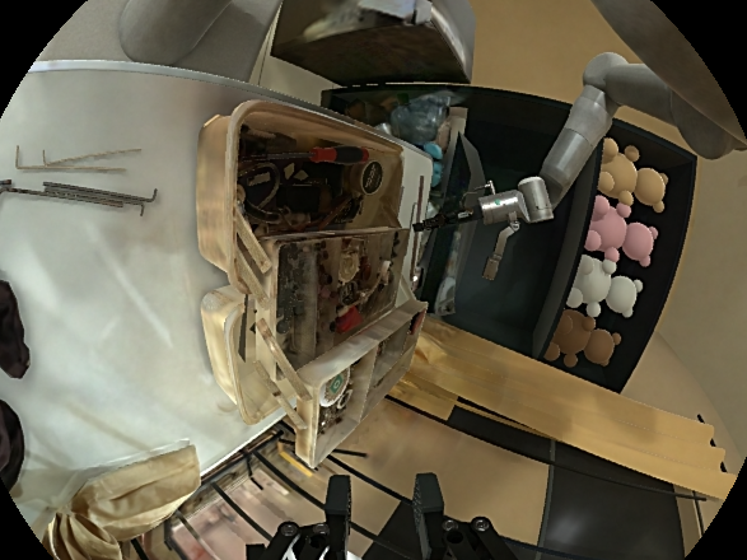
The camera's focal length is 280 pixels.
Measured only along the gripper's pointing direction, how far away from the fingertips is the spot at pixel (316, 243)? Use mm. 213 mm
my fingertips and the spot at pixel (267, 313), less than 100 mm apart? no
How far should the hand move laterally to line up with the spot at pixel (316, 243)? Use mm. left by 60 mm
In this camera frame, is the spot at pixel (316, 243) above or below where the gripper is pointing, i.e. should it move up or down? up
Could you estimate how far the spot at pixel (323, 379) is from the fingertips of the gripper? Use mm. 179 mm
